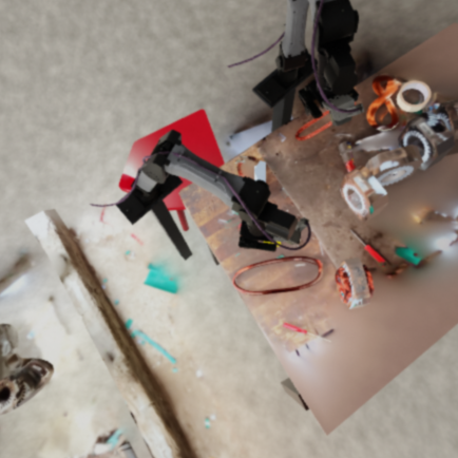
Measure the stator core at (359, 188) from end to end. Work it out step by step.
Actual span ≈ 15.6 cm
Opposite edges: (347, 173), (378, 214)
Span in the image = √((378 − 347)² + (214 − 173)²) = 51 px
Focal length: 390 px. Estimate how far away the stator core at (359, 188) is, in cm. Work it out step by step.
Distance = focal length × actual span / span in the image = 390 × 15.6 / 51 = 119.3 cm
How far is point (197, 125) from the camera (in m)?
1.74
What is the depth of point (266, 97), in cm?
132.3
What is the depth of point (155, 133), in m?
1.76
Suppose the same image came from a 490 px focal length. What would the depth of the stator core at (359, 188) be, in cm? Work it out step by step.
Distance = focal length × actual span / span in the image = 490 × 15.6 / 51 = 149.9 cm
